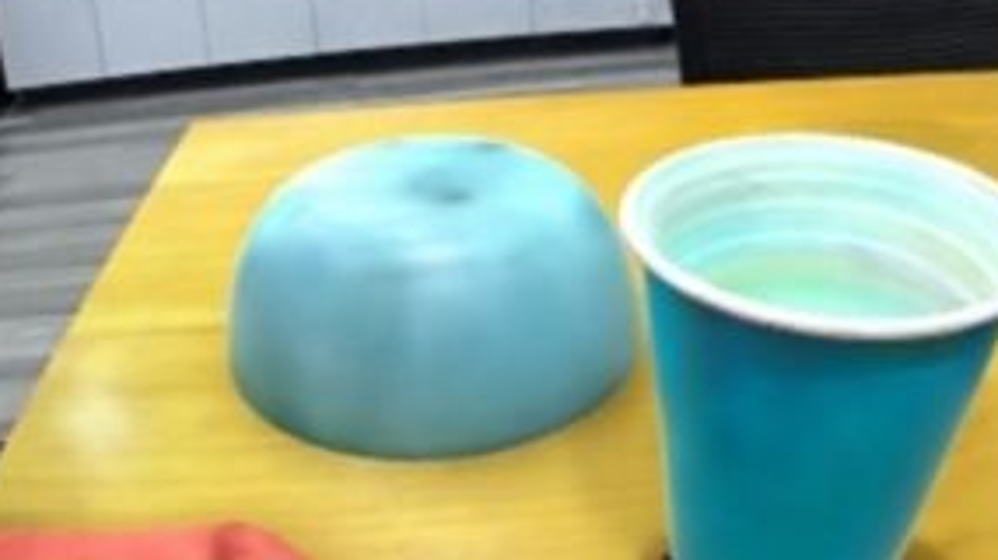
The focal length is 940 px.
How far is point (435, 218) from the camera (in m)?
0.322
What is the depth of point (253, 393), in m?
0.327
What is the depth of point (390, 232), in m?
0.315
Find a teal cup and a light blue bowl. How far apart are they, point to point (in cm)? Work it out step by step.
Teal cup: pixel (817, 484), depth: about 18.3 cm
Light blue bowl: pixel (358, 334), depth: about 30.0 cm
Gap across the image: about 11.2 cm
Depth gap = 30.0 - 18.3 = 11.7 cm
Distance = sqrt(gap across the image^2 + depth gap^2) = sqrt(11.2^2 + 11.7^2) = 16.2 cm
